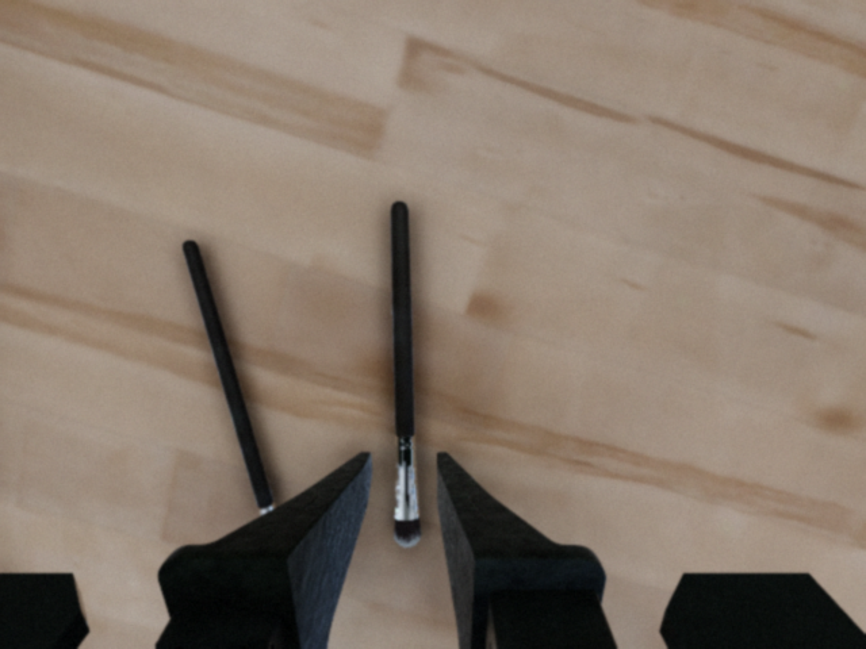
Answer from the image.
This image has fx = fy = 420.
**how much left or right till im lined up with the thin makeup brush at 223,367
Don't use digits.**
left by seven centimetres

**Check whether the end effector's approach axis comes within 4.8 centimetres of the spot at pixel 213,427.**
no

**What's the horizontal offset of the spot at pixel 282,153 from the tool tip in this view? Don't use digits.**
left by four centimetres

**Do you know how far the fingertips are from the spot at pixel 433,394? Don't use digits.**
three centimetres

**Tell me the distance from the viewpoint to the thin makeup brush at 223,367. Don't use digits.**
sixteen centimetres

